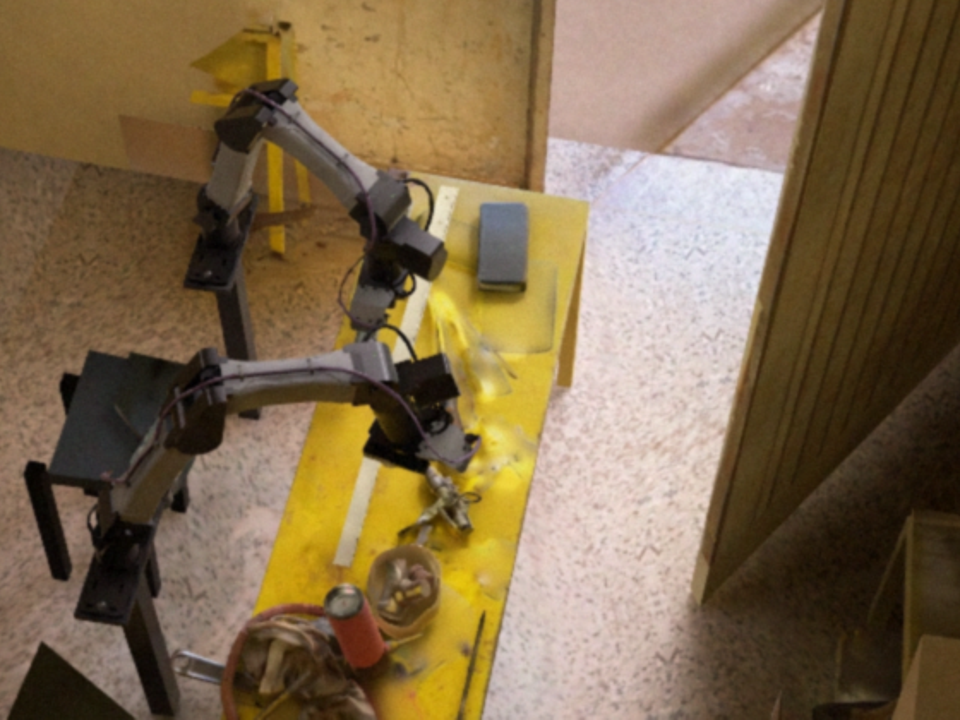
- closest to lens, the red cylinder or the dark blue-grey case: The red cylinder
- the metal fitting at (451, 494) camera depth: 9 ft
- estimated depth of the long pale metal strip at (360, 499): 9 ft
